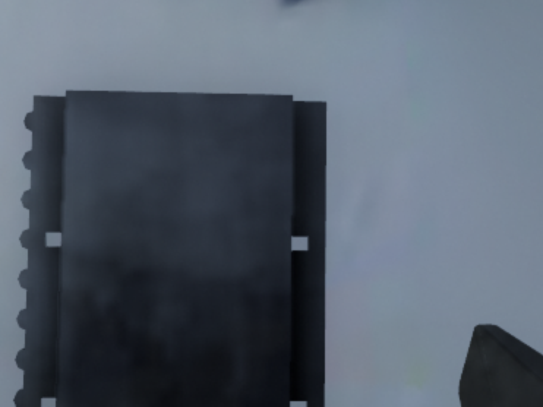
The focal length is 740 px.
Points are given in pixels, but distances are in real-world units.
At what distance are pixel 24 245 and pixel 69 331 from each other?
23 millimetres

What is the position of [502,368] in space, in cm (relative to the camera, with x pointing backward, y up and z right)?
(-10.5, -2.2, 3.1)

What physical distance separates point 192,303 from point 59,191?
0.04 meters

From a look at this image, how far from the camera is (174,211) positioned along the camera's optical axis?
0.16 metres

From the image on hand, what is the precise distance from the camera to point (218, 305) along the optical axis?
0.16 metres

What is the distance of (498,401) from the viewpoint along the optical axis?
10.6 cm

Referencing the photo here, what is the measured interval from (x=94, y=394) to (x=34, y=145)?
57 mm

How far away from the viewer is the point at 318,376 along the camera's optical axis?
0.17 meters

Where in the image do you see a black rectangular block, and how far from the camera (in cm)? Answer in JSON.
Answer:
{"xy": [160, 381], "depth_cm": 16.0}

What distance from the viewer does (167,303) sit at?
0.16m

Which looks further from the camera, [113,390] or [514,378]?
[113,390]

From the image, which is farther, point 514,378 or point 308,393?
point 308,393

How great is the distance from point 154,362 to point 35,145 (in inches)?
2.19

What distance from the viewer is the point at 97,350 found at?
159 millimetres

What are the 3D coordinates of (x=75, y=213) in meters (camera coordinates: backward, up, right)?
(-0.158, -0.002, -0.043)

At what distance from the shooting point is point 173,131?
161 millimetres

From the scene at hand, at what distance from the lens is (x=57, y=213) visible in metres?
0.17
